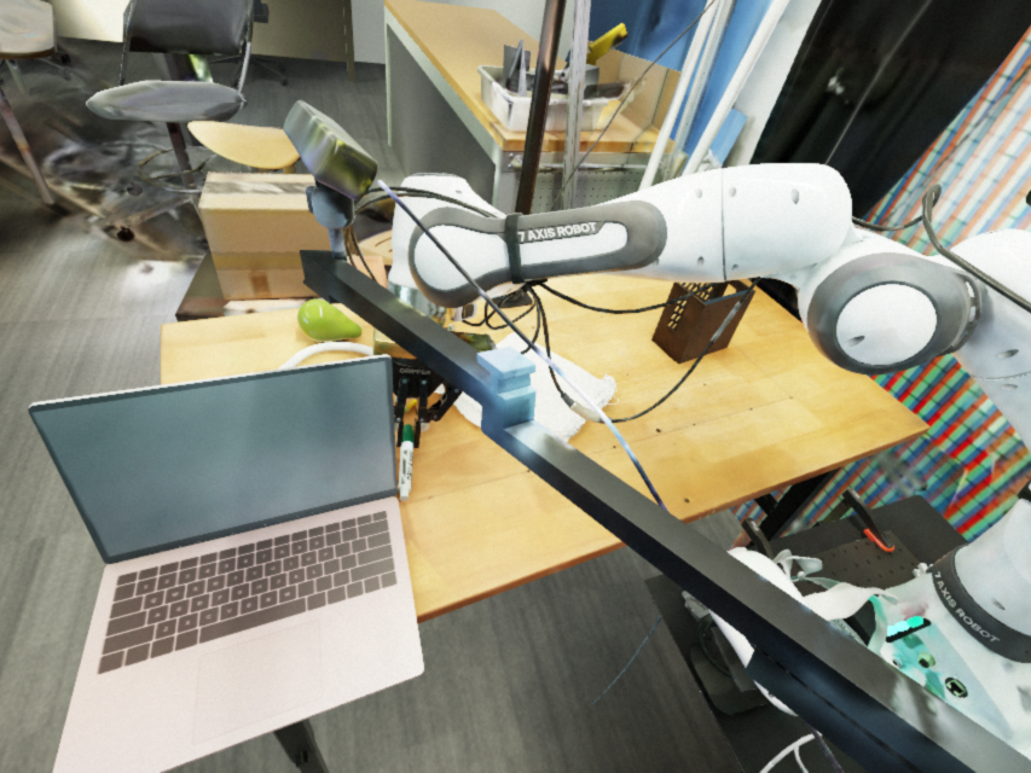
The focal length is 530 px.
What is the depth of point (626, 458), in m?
0.81
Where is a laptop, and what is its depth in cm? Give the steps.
Location: (220, 635)
Edges: (202, 379), (241, 743)
Apparent size = sqrt((241 - 202)^2 + (743 - 379)^2) = 366 px
Real size: about 33.3 cm
Depth = focal length * real size / apparent size = 530 * 33.3 / 366 = 48.2 cm
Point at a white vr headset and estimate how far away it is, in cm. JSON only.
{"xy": [838, 597], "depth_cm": 61.4}
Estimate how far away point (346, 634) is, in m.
0.55
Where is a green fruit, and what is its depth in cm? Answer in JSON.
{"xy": [314, 319], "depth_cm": 84.7}
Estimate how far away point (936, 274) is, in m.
0.42
